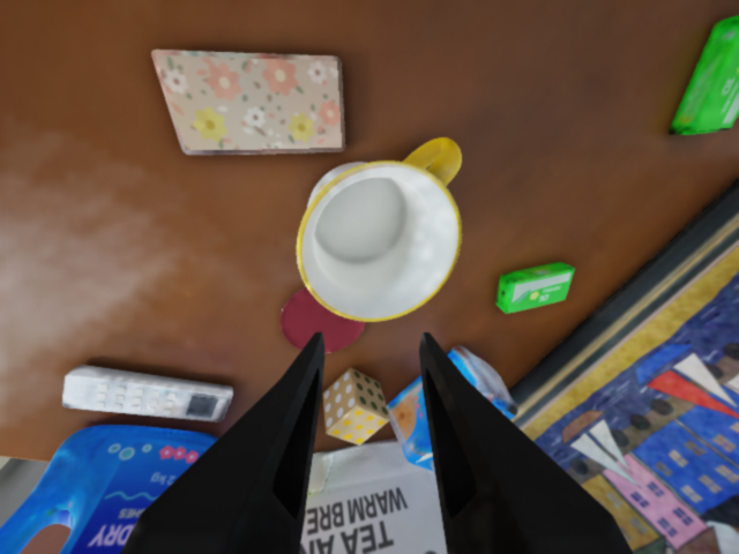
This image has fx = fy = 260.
- Depth of the beige dotted cube @ (346, 402) from the viewer (cm)?
- 28.4 cm
- Please determine whether the white remote control @ (106, 386) is closer to the camera than the floral rectangular case @ (268, 109). (yes/no)
- no
- Does the gap between the lens and the white mug @ (393, 267) exceed 10 cm? (yes/no)
- yes
- Quick one: pixel (719, 320) or pixel (440, 382), which is farther out from the camera?
- pixel (719, 320)
